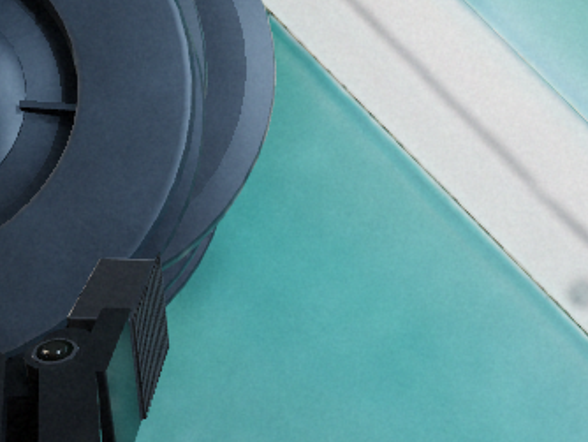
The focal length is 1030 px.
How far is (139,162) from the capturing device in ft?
0.662

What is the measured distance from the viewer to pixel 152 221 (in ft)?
0.654

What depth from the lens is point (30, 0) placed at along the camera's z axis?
21.7 centimetres

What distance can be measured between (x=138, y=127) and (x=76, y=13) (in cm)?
2.7

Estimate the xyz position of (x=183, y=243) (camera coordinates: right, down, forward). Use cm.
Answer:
(-2.5, 0.5, 23.8)

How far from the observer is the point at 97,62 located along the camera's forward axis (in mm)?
207

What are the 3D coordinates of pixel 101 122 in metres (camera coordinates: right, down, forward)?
(-0.037, -0.019, 0.204)

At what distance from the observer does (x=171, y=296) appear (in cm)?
29.0

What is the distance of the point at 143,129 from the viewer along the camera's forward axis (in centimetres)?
20.4

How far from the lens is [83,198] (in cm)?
20.0

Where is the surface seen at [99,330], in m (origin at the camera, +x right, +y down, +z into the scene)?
(-0.025, 0.014, 0.136)

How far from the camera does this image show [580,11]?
324mm

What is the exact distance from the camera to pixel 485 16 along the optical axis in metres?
0.324
